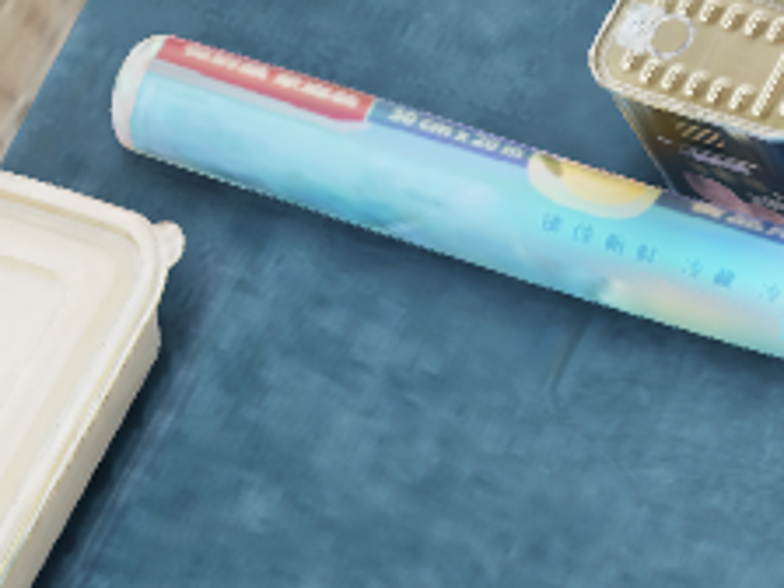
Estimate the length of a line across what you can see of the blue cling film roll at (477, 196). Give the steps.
Physical span ≈ 4.6 cm
Opposite edges: (458, 258), (496, 137)
Span in pixels = √((496 - 458)² + (258 - 137)²) = 127 px
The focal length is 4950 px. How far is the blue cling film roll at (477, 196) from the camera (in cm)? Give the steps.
Depth = focal length × physical span / span in pixels = 4950 × 4.6 / 127 = 179.3 cm
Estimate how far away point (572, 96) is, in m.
1.838
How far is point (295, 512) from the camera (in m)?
1.786
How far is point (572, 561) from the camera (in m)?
1.744
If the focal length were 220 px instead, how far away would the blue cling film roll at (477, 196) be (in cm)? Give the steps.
Depth = focal length × physical span / span in pixels = 220 × 4.6 / 127 = 8.0 cm
